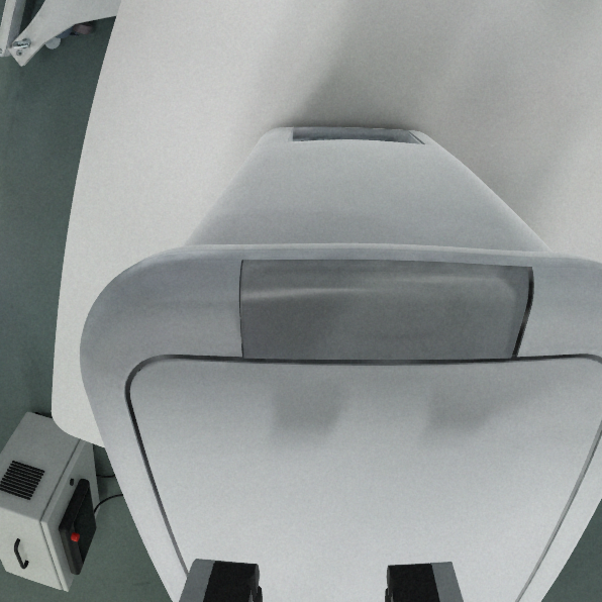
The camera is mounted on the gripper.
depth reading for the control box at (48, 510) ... 131.5 centimetres.
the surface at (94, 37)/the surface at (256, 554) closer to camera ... The surface at (256, 554).
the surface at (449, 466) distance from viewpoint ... 15.4 centimetres.
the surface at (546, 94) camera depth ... 39.8 centimetres.
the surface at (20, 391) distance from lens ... 161.6 centimetres.
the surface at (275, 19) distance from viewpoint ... 38.6 centimetres.
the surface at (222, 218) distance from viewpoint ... 20.2 centimetres.
